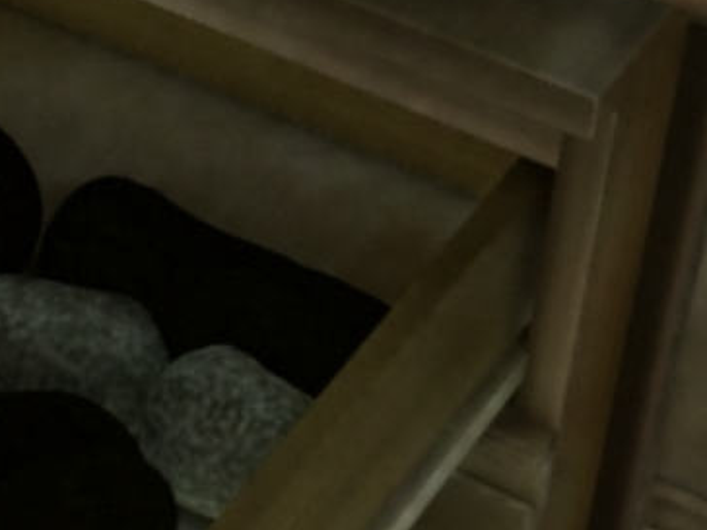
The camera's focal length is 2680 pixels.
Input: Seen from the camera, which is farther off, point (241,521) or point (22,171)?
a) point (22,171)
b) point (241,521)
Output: a
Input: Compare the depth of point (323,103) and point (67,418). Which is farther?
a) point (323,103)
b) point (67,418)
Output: a
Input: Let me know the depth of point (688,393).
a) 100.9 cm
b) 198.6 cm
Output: a
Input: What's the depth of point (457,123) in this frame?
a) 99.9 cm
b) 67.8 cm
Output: a
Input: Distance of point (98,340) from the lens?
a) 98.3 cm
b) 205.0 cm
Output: a
